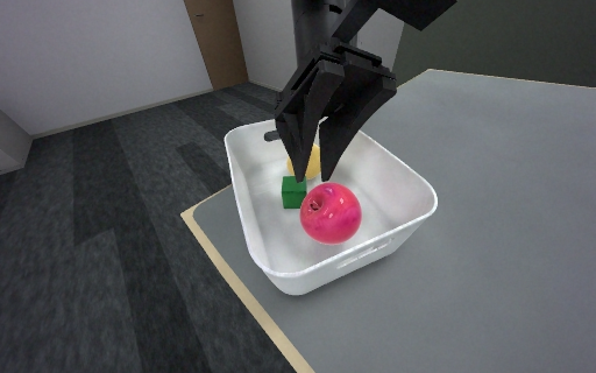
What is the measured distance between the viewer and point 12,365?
30.84 inches

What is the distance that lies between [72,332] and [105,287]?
0.193 m

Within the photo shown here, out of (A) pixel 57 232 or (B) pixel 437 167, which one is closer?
(B) pixel 437 167

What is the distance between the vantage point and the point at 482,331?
189mm

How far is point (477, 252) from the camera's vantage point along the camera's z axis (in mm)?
247

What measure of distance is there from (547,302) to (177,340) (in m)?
1.152

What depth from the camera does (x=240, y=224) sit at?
29.8cm

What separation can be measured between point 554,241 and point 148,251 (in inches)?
62.07

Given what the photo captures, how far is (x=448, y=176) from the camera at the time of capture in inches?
13.98

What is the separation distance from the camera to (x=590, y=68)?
0.798 metres

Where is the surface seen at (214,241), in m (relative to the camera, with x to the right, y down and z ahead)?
(-0.124, 0.083, 0.277)

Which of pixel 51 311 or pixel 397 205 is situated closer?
pixel 397 205

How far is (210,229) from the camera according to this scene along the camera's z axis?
0.964 feet

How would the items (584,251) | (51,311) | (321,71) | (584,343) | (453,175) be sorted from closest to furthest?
(321,71)
(584,343)
(584,251)
(453,175)
(51,311)

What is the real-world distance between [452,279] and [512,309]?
0.055 meters

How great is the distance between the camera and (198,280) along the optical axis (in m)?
0.998

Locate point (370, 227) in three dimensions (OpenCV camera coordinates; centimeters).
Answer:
(10.9, 6.2, 27.8)
